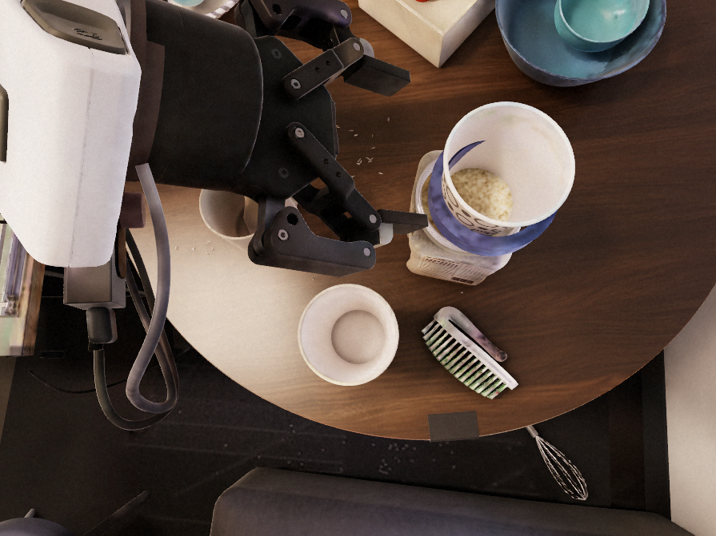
How far away does the teal scoop located at (595, 25) sit from the point where this was shot? Measure in centimetres. Answer in JSON. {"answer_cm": 55.0}
How far does pixel (457, 470) sit from the whisk located at (583, 496)? Measure in centimetres. Answer in JSON. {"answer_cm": 36.3}
which one closer to camera, the whisk located at (583, 496) or the scrub brush located at (470, 329)? Answer in JSON. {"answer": "scrub brush"}
Length of the straight line joining pixel (370, 65) and the teal scoop located at (595, 25)? Measure in centimetres. Answer in JSON. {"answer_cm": 42.5}
How far back from the lens is pixel (479, 155)? Measure in centimetres. Answer in JSON. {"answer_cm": 38.9}
How far off is pixel (563, 104) from whoever took this picture? Measure in centimetres. Answer in JSON. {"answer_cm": 54.7}
What's the as-the-crow-flies distance from pixel (123, 515) to the scrub brush located at (470, 329)? Measure in centimetres. Answer in JSON. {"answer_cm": 143.6}
Estimate the real-world distance between pixel (380, 385) and the patterned cup located at (514, 149). Measure in centimetres. Answer in JSON. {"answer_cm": 28.0}
